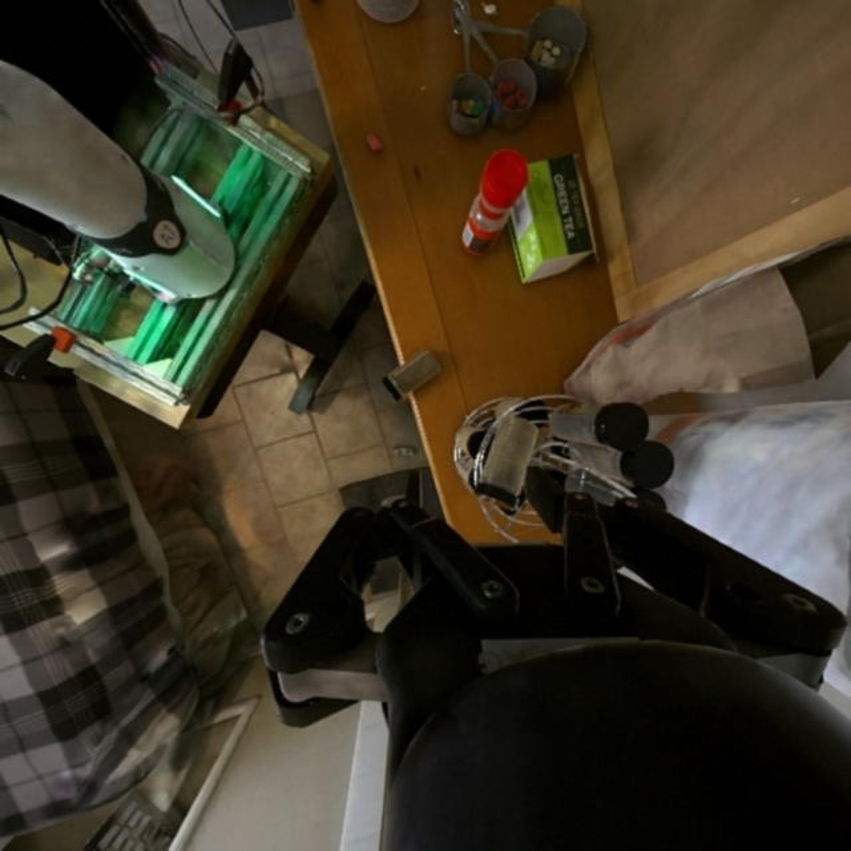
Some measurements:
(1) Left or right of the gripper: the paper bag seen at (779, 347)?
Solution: right
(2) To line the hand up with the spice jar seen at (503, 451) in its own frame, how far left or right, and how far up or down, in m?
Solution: right: 0.051 metres / down: 0.019 metres
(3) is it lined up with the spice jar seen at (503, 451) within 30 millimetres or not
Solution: no
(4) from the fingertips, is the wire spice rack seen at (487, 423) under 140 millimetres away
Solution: no
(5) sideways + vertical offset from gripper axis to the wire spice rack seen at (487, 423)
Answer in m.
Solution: right: 0.079 metres / down: 0.035 metres
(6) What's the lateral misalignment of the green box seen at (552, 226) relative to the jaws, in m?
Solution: right: 0.153 metres
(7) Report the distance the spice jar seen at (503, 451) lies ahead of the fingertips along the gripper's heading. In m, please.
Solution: approx. 0.104 metres
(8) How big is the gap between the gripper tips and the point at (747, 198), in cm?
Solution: approx. 43.5 centimetres
